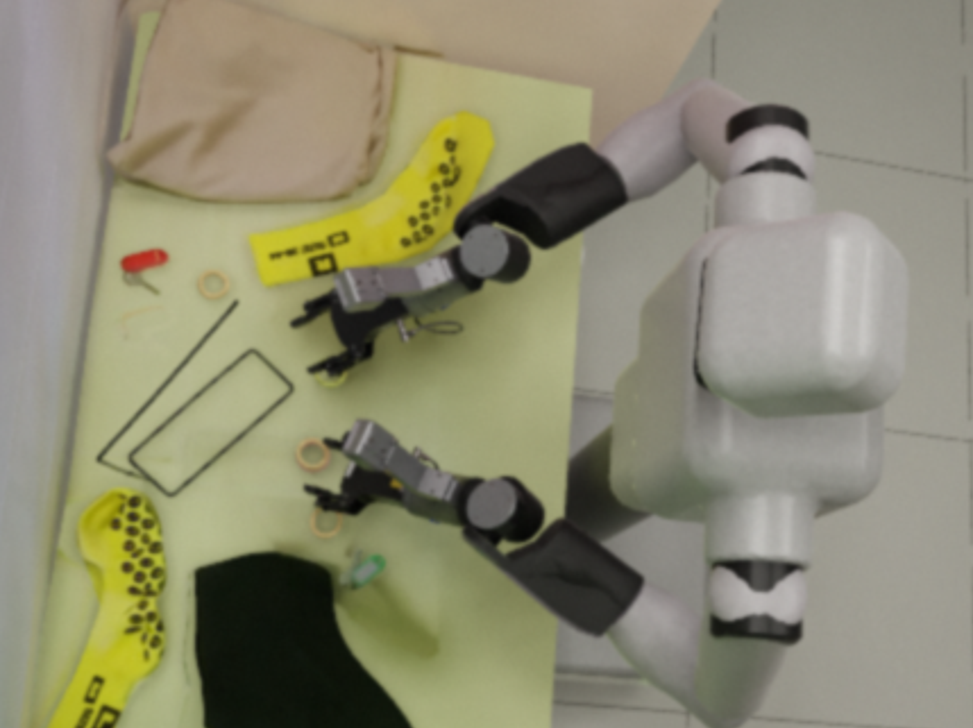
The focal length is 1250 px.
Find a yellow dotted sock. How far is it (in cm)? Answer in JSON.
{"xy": [121, 577], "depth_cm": 145.8}
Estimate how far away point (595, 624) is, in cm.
136.1
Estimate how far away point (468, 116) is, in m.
1.701
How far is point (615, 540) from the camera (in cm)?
212.1
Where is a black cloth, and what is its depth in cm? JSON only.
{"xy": [250, 618], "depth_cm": 146.8}
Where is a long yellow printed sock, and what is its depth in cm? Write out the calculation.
Pixel: (422, 200)
Edge pixels: (267, 285), (491, 150)
Apparent span = sqrt((491 - 267)**2 + (285 - 150)**2) = 262 px
Physical span ~ 35.5 cm
Depth = focal length * physical span / apparent span = 1250 * 35.5 / 262 = 169.4 cm
